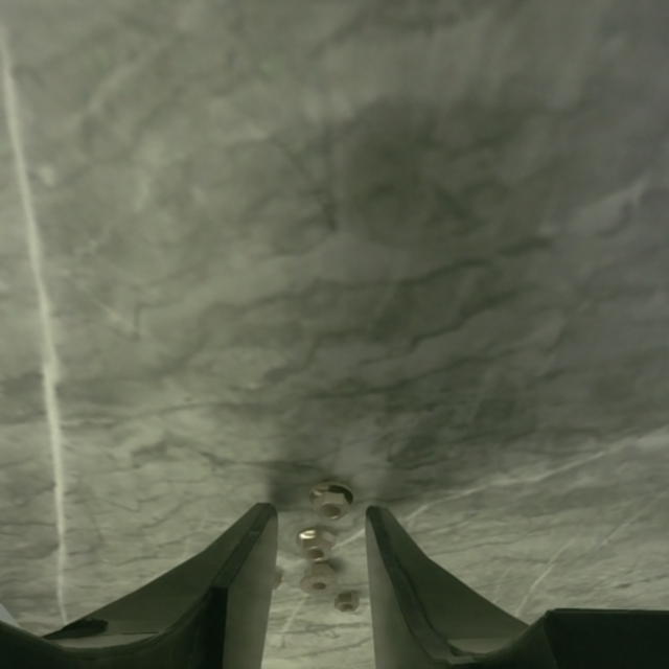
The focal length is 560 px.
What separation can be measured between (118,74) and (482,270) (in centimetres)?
6.7

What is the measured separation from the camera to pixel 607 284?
4.09 inches

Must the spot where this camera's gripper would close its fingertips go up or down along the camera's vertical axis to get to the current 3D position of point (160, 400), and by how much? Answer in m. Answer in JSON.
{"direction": "up", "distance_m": 0.026}

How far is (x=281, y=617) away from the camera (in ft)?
0.630

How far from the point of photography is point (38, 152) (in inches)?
3.46

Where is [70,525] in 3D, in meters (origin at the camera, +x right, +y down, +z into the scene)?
(-0.073, 0.053, 0.156)

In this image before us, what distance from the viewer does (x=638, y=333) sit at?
0.111 m

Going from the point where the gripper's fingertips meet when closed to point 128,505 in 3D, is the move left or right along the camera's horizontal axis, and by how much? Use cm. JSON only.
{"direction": "left", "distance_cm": 5.1}

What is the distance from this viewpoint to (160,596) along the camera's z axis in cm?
8.2

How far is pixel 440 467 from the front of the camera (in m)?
0.139

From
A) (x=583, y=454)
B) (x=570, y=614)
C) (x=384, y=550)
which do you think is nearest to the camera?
(x=570, y=614)

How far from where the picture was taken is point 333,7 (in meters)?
0.075

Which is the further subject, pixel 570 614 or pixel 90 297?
pixel 90 297

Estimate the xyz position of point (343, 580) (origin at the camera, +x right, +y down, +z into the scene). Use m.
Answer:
(0.003, 0.077, 0.176)

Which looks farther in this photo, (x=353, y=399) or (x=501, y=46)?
(x=353, y=399)

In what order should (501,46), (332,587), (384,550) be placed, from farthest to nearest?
(332,587) > (384,550) > (501,46)

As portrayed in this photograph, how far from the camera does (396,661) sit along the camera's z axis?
8.4 centimetres

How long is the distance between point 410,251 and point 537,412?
0.053 m

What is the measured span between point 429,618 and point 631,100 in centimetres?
7.9

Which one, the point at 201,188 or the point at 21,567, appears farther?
the point at 21,567

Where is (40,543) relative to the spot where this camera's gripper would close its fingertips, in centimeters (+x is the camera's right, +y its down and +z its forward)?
(-8.1, 2.0, 2.3)

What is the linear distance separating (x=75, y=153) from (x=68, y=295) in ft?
0.095

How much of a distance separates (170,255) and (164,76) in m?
0.030

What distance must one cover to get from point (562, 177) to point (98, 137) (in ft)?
0.240

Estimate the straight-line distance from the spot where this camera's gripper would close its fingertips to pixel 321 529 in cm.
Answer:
2.1

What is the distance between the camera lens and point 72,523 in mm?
155

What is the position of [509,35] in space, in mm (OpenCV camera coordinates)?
(24, -41, 77)
